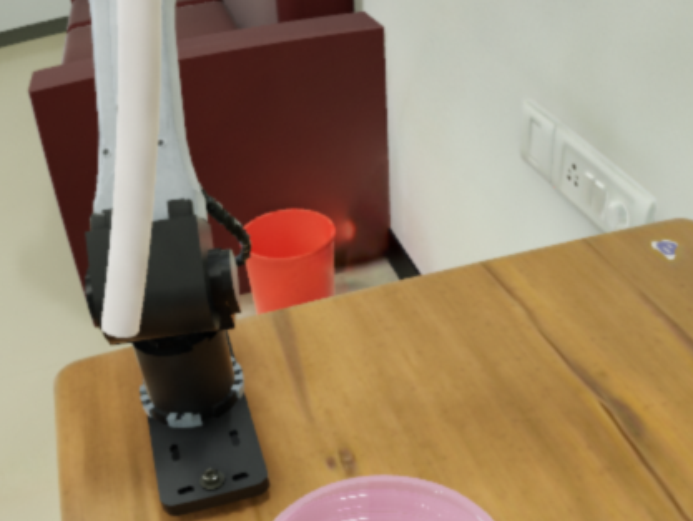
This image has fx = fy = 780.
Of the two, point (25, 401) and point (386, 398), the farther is point (25, 401).
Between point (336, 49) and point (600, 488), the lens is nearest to point (600, 488).
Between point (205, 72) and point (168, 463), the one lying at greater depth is point (205, 72).
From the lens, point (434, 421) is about fifty-one centimetres away.
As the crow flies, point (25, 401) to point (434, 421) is one hundred thirty-three centimetres.
